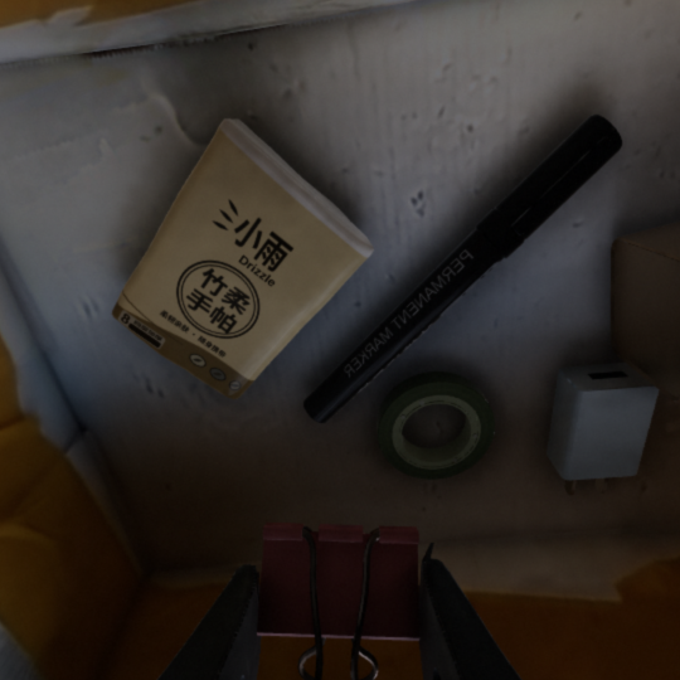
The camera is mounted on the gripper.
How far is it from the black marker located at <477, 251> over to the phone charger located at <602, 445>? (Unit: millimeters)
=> Around 92 millimeters.
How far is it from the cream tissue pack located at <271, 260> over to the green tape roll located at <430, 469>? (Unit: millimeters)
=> Around 110 millimeters.
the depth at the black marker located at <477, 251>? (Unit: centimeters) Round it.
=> The black marker located at <477, 251> sits about 15 centimeters away.
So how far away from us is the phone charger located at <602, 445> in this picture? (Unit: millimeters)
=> Somewhere near 178 millimeters.
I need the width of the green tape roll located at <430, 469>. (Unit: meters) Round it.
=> My estimate is 0.05 meters.
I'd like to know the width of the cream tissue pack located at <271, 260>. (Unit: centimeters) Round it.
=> Around 5 centimeters, I'd say.
